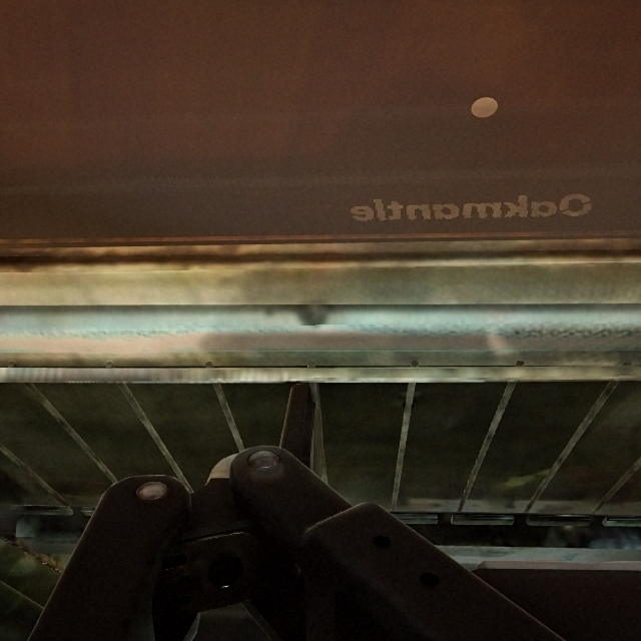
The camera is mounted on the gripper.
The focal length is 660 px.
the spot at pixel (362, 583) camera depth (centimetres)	8.2
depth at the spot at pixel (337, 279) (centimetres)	11.8
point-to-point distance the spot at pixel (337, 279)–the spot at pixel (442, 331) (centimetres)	2.1
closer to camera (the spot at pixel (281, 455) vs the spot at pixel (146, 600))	spot at pixel (146, 600)
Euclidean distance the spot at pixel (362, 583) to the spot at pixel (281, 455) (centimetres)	3.5
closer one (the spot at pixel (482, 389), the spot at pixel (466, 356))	spot at pixel (466, 356)
